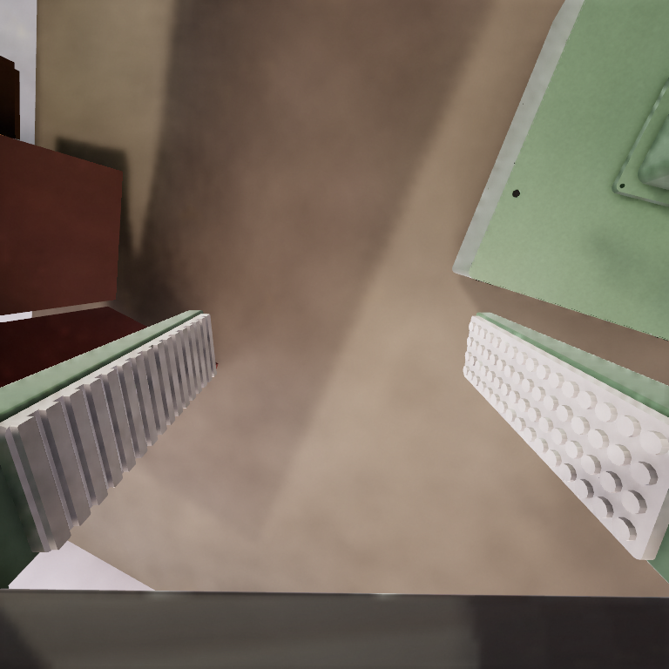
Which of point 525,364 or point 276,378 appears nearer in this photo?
point 525,364

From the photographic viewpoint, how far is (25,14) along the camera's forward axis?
0.952 meters

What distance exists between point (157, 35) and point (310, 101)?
0.508 metres

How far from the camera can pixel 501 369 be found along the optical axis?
0.273 ft

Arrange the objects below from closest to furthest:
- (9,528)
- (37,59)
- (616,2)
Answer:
(9,528), (616,2), (37,59)

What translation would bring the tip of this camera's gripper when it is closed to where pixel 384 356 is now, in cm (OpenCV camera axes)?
(15.1, 6.8, 83.2)

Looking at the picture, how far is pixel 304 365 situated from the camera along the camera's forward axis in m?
1.026

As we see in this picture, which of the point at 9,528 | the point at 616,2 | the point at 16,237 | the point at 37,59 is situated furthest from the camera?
the point at 37,59

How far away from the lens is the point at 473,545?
1023 mm

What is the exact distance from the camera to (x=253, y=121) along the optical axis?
89.3 cm

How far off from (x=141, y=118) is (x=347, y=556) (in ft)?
5.362

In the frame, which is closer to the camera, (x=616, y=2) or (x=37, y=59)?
(x=616, y=2)

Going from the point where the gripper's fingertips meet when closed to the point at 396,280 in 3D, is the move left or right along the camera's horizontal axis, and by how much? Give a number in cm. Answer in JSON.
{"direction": "right", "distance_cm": 17.6}

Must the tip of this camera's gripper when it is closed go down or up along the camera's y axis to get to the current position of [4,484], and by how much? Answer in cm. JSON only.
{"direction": "down", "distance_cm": 2.1}

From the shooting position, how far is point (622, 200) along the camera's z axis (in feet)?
1.558

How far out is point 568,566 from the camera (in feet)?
3.151

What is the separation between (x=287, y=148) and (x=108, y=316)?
83.7 centimetres

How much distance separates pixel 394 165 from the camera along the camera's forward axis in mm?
830

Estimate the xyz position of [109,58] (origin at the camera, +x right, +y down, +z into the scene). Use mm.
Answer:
(-686, -839, 955)

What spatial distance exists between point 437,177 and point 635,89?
0.405 m

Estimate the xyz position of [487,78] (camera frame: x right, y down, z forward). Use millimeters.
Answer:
(361, -604, 741)

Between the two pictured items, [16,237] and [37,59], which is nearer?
[16,237]

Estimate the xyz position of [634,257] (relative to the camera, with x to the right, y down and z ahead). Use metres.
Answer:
(0.466, -0.120, 0.487)

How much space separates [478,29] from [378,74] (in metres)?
0.237

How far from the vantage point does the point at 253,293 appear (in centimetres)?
101.3

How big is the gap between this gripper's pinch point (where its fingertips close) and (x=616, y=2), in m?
0.669

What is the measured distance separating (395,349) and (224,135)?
81.0 cm
